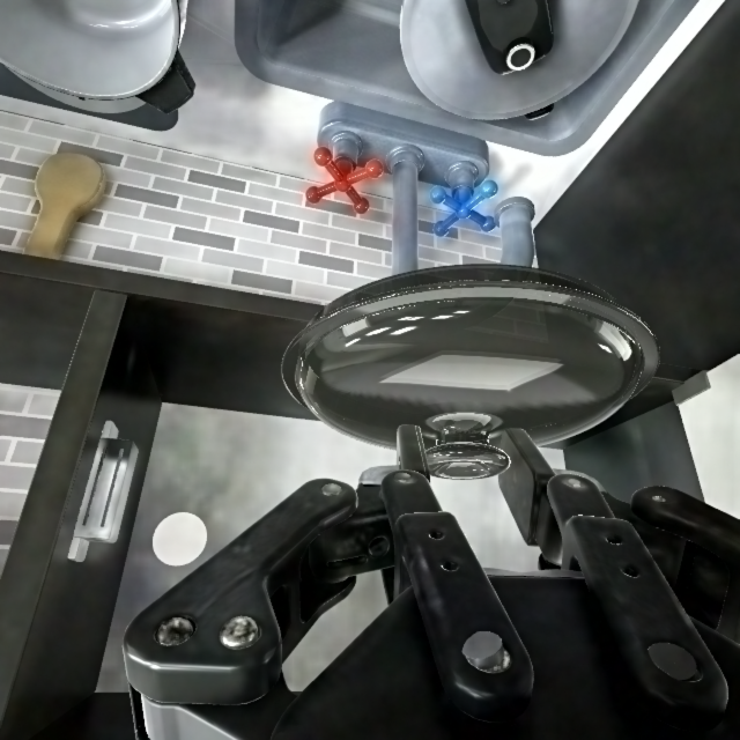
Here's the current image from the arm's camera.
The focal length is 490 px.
How far off is the red faucet handle at (345, 176) from the dark grey lid at (554, 361) in mm? Digits only.
Answer:
249
Can you tell me whether the dark grey lid at (554, 361) or the wooden utensil at (65, 186) is closer to the camera?
Answer:
dark grey lid
How far away from the viewer does the blue faucet handle at (463, 202) sit in mm? Digits only.
Answer:
351
How far does the camera sit from the tap spout at (402, 264) in mm? Digits only.
Answer:
310
Which object, the red faucet handle at (345, 176) or the spot at pixel (272, 511), has more distance to the camera?
Answer:
red faucet handle at (345, 176)
